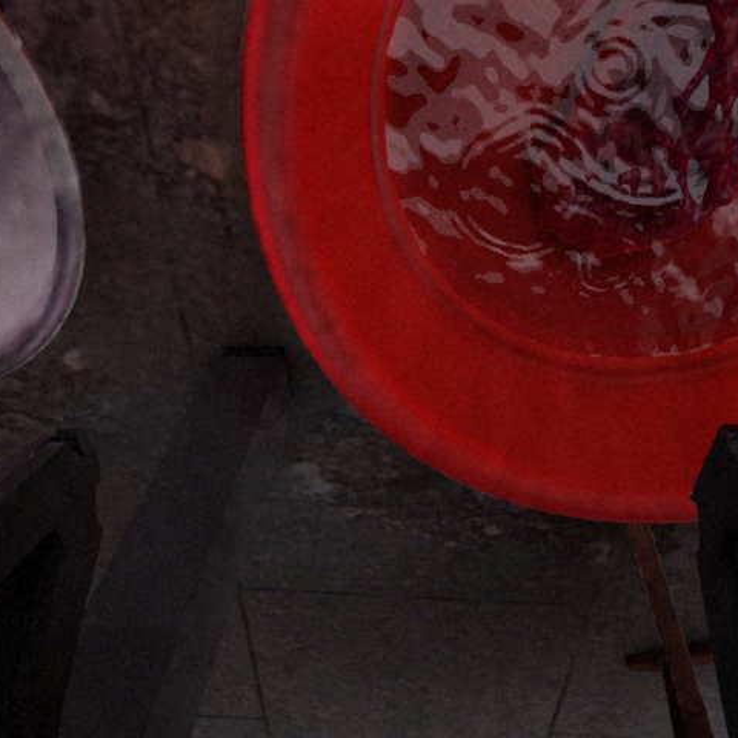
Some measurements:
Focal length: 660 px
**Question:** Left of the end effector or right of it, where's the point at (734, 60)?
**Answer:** Right

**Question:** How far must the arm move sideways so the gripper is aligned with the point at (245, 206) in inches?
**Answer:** Left 5.2in

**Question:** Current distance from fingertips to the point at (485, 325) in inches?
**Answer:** 14.9in

